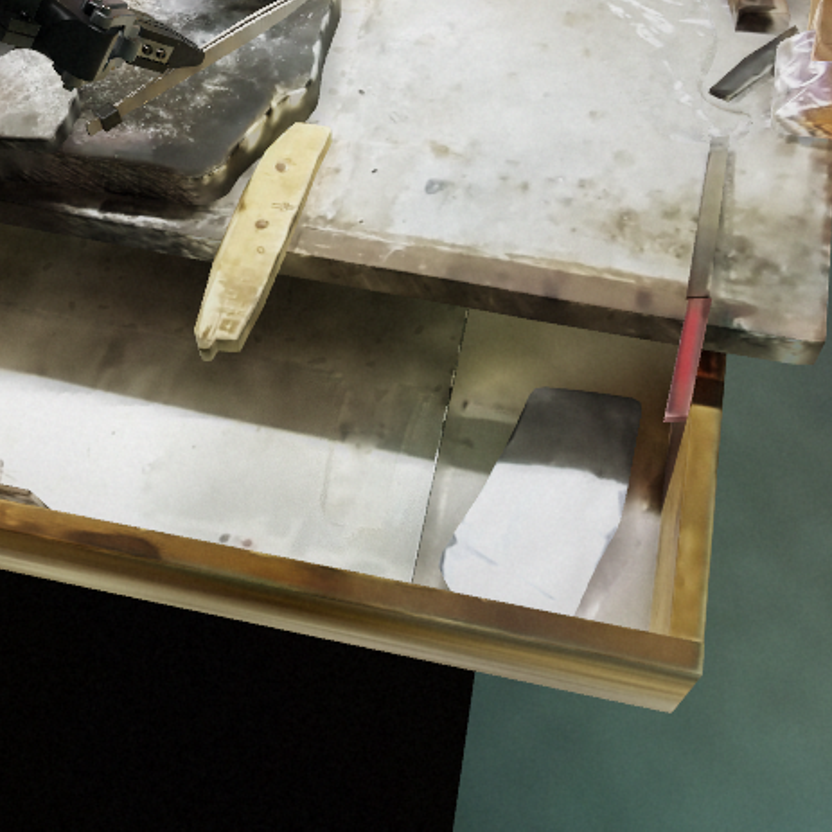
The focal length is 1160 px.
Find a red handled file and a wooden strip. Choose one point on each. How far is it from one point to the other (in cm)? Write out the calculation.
Red handled file: at (692, 353), depth ≈ 58.7 cm
Wooden strip: at (241, 299), depth ≈ 61.6 cm
Gap across the image ≈ 23.3 cm
Depth gap = 61.6 - 58.7 = 2.9 cm
Straight-line distance = sqrt(gap across the image^2 + depth gap^2) = sqrt(23.3^2 + 2.9^2) = 23.5 cm
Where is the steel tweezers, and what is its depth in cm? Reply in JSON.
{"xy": [245, 29], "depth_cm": 65.0}
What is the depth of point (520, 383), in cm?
72.5
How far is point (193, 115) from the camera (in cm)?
66.3
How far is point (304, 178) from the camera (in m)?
0.660
